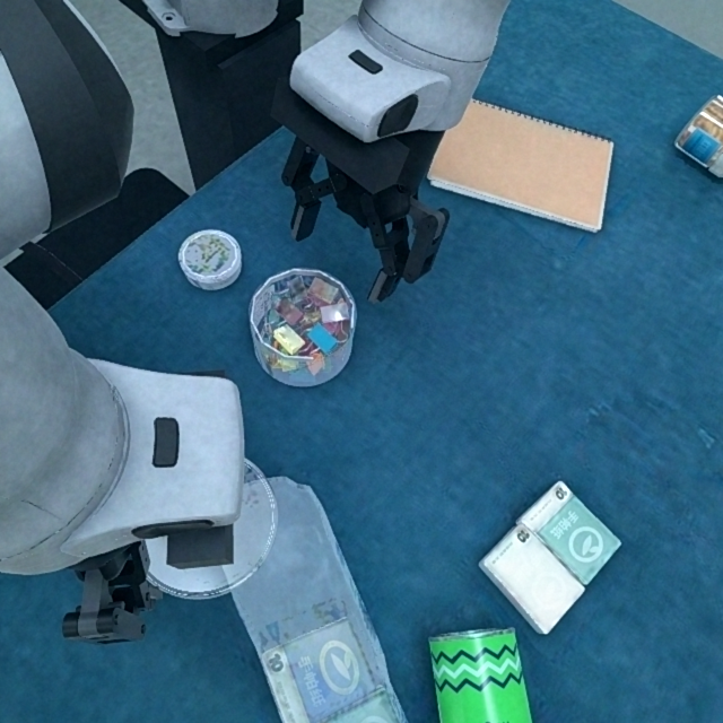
**depth of the tan notebook at x=519, y=165**
27.0 inches

**Please report the distance between the lens and the surface at x=585, y=177.**
27.1 inches

**Estimate the true distance between the tan notebook at x=519, y=165 and the surface at x=14, y=134.**
23.8 inches

**Can you tell how far the surface at x=445, y=62 is from the camera?**
13.2 inches

**distance from camera to the surface at x=589, y=193?**
26.7 inches

**The surface at x=202, y=139 — depth?**
35.5 inches

**What distance is there between the surface at x=589, y=193 and the surface at x=445, y=62?**
16.1 inches

**What's the spatial distance between the surface at x=202, y=139 and the surface at x=585, y=177?**
22.7 inches

